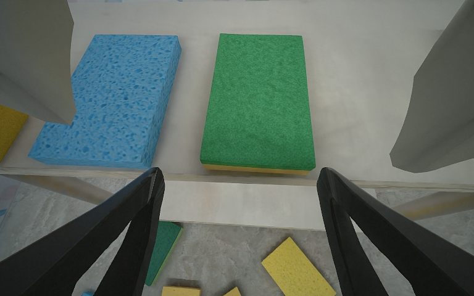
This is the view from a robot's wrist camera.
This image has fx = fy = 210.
[request] I'd like the distance from the camera to the green cleaning sponge seen at (256, 133). Measure in metres. No need to be exact.
[reply] 0.13 metres
[request] What would you say the width of the green cleaning sponge seen at (256, 133) is, in metres? No need to be exact.
[reply] 0.07 metres
